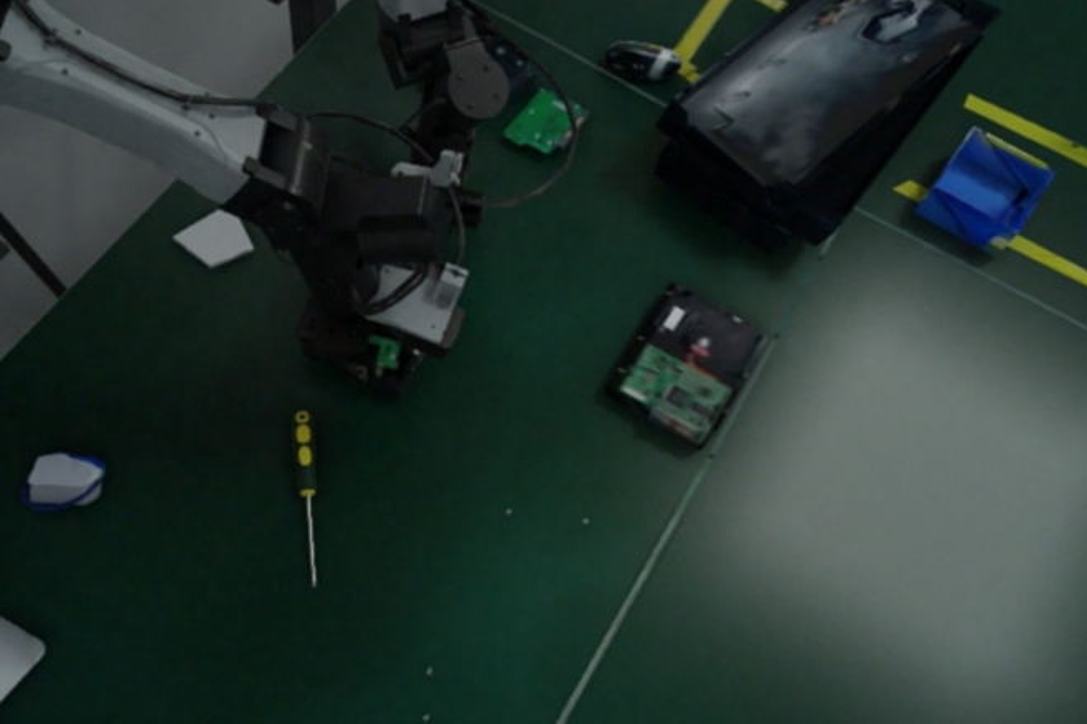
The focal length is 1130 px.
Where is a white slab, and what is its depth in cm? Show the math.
Position in the image: (200, 238)
Opposite edges: (191, 252), (242, 227)
Size in pixels = sqrt((242 - 191)**2 + (252 - 227)**2) = 57 px
Real size ~ 5.6 cm
Depth = focal length * real size / size in pixels = 1130 * 5.6 / 57 = 111.0 cm
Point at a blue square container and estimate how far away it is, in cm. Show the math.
Position in the image: (993, 183)
Opposite edges: (958, 235), (1012, 146)
Size in pixels = sqrt((1012 - 958)**2 + (235 - 146)**2) = 104 px
Real size ~ 11.3 cm
Depth = focal length * real size / size in pixels = 1130 * 11.3 / 104 = 122.8 cm
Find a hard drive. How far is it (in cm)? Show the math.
Position in the image: (675, 393)
Opposite edges: (636, 336), (737, 394)
Size in pixels = sqrt((737 - 636)**2 + (394 - 336)**2) = 116 px
Real size ~ 10.9 cm
Depth = focal length * real size / size in pixels = 1130 * 10.9 / 116 = 106.2 cm
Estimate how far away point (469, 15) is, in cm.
111.0
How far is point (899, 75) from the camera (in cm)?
119.7
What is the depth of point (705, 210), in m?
1.19
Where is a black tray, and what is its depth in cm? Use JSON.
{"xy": [764, 127], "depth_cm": 114.9}
